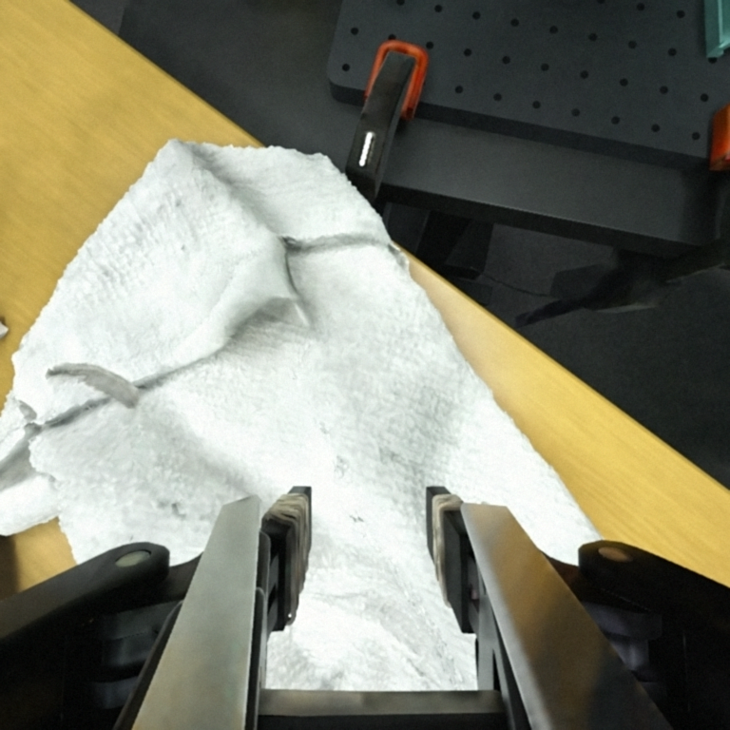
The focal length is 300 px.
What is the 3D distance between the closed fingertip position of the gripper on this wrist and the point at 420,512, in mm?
28

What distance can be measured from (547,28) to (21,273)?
1.155 ft

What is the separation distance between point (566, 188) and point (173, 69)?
291 mm

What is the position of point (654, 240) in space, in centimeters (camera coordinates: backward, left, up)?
(-20.4, -19.9, 8.5)

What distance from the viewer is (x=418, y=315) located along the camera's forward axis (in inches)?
5.57

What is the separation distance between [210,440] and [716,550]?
10.40 inches

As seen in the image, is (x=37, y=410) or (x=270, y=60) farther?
(x=270, y=60)

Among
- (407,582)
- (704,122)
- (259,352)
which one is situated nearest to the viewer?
(407,582)

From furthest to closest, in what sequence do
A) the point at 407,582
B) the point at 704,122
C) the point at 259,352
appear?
1. the point at 704,122
2. the point at 259,352
3. the point at 407,582

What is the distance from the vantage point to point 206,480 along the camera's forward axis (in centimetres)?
13.9

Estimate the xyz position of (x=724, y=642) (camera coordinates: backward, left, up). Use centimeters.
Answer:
(-4.1, -5.0, -3.8)

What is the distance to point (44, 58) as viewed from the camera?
170 millimetres

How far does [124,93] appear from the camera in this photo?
6.63 inches

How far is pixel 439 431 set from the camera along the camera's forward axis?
0.445 ft

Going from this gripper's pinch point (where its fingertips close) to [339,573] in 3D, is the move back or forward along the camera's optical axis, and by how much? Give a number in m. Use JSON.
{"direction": "forward", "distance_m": 0.035}

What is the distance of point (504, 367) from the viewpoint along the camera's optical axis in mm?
158

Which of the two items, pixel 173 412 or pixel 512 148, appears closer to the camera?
pixel 173 412

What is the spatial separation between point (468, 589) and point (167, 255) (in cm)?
18.3

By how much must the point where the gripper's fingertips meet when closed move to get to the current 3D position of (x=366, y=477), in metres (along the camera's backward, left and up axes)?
(-0.017, 0.001, 0.006)

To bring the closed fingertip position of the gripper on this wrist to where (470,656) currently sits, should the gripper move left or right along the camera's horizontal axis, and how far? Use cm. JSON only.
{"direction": "right", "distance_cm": 4.0}

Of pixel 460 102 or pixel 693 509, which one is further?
pixel 460 102

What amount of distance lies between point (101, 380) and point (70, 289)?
0.047 metres

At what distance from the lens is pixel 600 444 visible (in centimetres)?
15.5

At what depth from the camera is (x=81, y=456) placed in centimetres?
12.2

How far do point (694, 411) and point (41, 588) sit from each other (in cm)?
170.6

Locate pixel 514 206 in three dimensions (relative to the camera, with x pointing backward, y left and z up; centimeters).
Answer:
(-20.3, -10.3, 10.9)

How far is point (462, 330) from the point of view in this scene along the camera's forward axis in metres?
0.159
